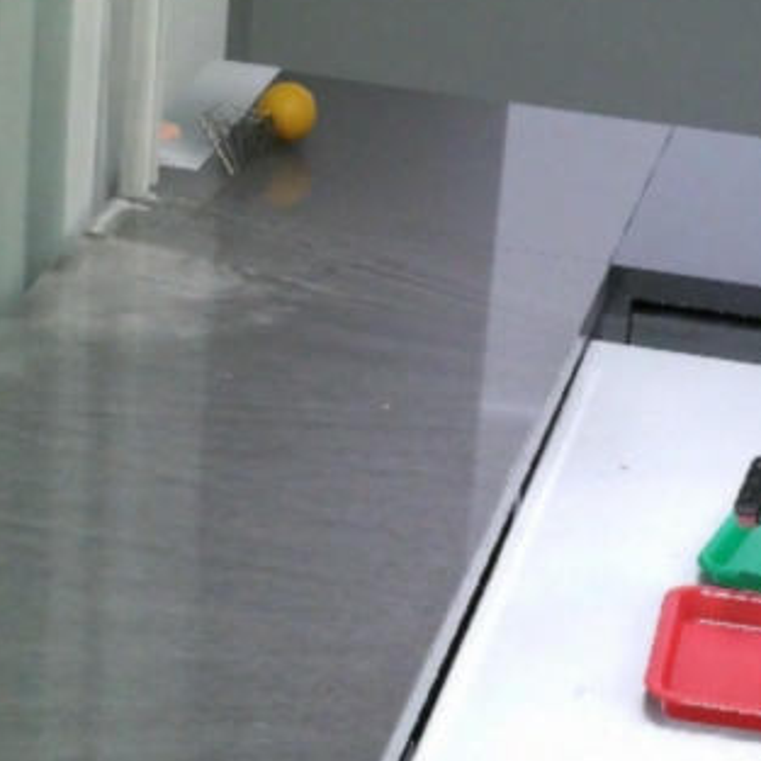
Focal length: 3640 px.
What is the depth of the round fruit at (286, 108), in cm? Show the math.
Actual size ~ 7.3 cm
Endpoints: (286, 83), (286, 142)
Apparent size = 142 - 83 = 59 px
Depth = focal length * actual size / apparent size = 3640 * 7.3 / 59 = 450.4 cm
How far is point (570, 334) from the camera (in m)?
3.993
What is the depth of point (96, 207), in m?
4.292
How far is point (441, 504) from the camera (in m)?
3.530
